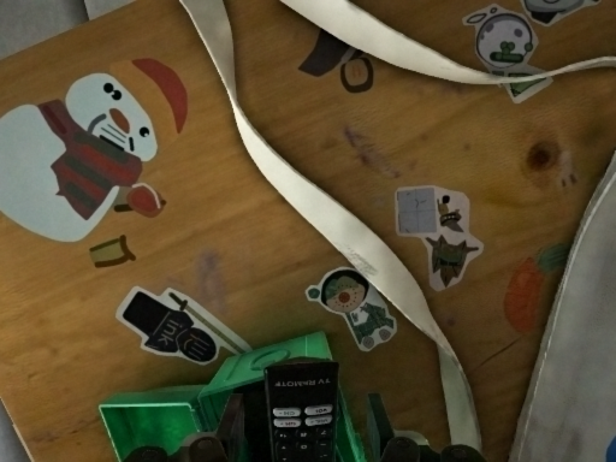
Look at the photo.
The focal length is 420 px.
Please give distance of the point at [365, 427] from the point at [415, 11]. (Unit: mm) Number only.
274
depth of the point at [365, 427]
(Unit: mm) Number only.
292
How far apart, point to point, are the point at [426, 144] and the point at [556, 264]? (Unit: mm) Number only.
117
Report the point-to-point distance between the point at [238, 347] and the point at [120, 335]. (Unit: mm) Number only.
80
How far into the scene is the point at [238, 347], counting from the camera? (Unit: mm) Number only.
285
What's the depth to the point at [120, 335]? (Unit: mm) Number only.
284
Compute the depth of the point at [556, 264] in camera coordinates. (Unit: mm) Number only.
279
